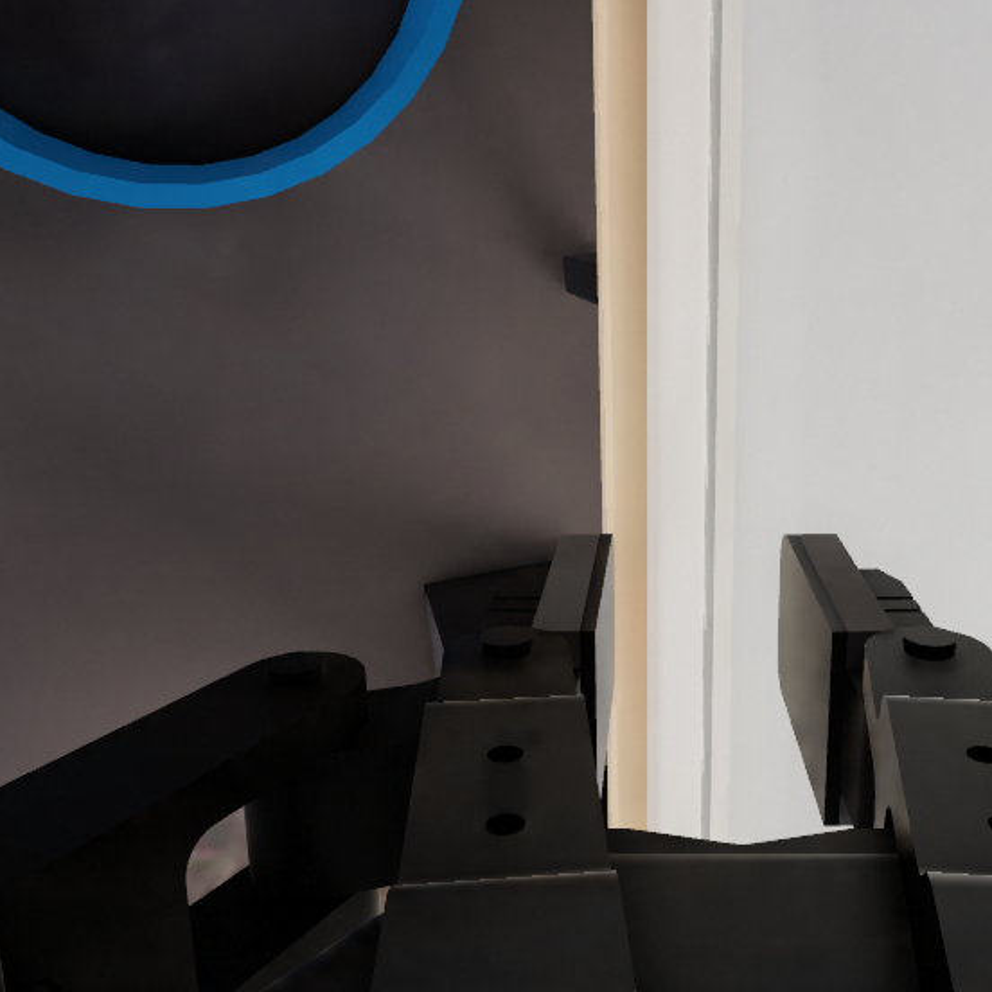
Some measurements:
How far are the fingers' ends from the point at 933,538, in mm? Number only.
83
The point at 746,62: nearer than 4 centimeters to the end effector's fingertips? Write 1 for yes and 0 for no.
0
